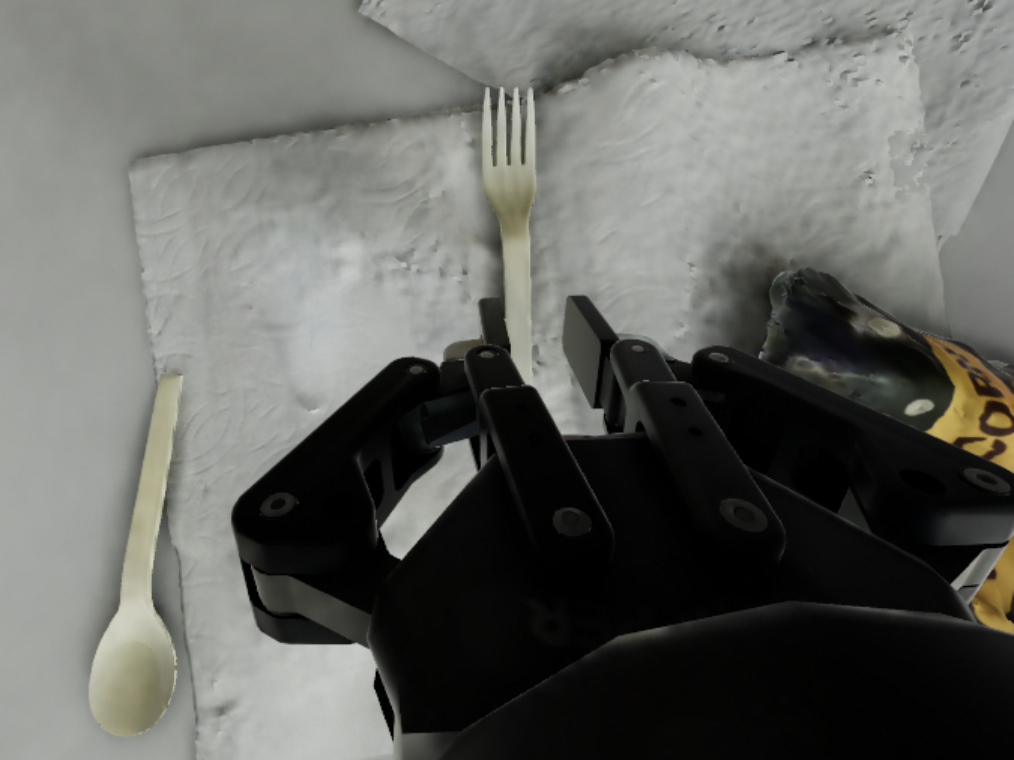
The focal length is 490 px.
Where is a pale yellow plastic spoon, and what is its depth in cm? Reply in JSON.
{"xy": [129, 643], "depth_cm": 20.7}
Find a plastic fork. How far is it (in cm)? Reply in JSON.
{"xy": [511, 191], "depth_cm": 21.2}
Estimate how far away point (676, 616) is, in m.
0.064
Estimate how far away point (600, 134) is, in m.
0.199
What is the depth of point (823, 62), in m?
0.212
